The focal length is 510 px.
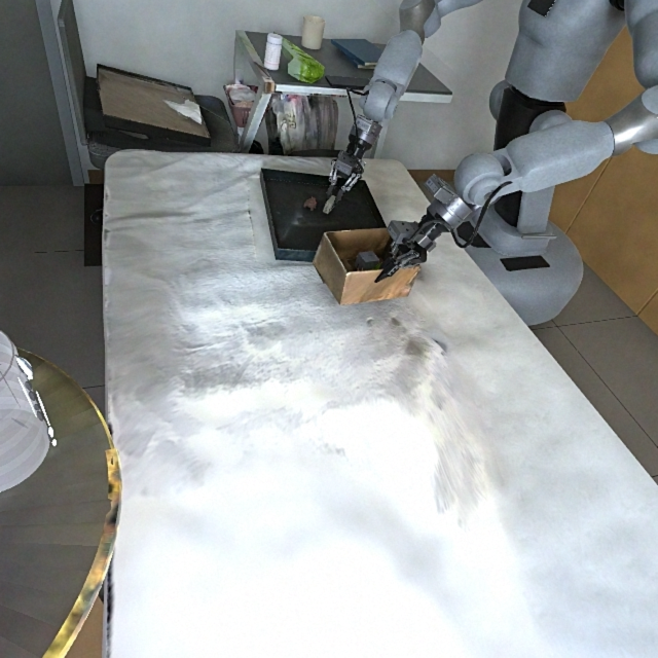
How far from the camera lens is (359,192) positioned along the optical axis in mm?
1617

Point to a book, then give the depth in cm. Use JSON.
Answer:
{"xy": [369, 50], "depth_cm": 181.9}

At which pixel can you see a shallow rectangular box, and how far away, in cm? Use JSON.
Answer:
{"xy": [121, 105], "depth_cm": 164.3}

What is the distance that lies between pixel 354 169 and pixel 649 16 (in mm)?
695

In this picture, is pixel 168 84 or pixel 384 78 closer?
pixel 384 78

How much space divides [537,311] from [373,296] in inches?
33.26

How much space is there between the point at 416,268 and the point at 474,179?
0.799ft

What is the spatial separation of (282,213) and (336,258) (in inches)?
15.67

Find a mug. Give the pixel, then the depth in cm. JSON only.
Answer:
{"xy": [315, 34], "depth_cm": 177.4}

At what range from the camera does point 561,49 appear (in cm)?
125.8

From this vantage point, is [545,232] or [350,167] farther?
[545,232]

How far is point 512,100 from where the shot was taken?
1421mm

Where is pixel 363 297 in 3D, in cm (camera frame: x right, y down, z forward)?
(7.8, -7.1, 114.3)

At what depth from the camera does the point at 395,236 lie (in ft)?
3.334

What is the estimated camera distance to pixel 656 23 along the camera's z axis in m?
1.018

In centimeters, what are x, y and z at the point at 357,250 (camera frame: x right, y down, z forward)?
(6.9, -19.1, 123.2)

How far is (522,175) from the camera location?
3.157ft

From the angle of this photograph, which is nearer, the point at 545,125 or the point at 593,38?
the point at 593,38

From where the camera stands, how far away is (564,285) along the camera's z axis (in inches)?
67.67

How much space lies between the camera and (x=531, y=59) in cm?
132.2

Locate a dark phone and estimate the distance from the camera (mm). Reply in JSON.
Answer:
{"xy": [342, 83], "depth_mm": 1605}
